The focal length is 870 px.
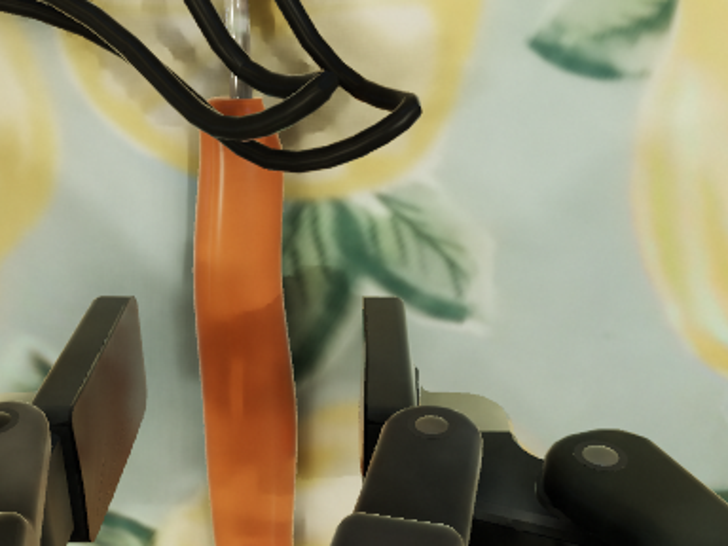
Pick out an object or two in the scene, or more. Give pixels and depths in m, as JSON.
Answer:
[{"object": "kitchen utensil", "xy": [232, 222], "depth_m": 0.150}]

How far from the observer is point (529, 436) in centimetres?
17.8

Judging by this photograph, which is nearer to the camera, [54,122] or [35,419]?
[35,419]

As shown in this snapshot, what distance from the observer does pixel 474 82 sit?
6.13 inches

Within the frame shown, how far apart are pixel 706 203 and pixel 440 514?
0.331ft

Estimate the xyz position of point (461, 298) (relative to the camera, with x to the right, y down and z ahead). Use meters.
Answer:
(0.019, 0.005, 0.168)

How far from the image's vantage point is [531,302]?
169 mm

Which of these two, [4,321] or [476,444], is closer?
[476,444]

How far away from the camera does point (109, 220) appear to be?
0.16 meters

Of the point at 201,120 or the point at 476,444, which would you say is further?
the point at 201,120

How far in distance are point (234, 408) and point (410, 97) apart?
0.222 ft

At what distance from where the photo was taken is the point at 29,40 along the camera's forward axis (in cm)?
15.2

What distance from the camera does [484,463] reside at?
10.6 centimetres

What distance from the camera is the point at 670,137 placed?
0.524 ft

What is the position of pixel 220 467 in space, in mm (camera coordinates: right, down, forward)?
(-27, 37, 167)

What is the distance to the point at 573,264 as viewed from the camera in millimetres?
167

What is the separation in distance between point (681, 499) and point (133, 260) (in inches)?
4.30

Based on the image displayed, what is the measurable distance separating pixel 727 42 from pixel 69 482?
0.13 meters
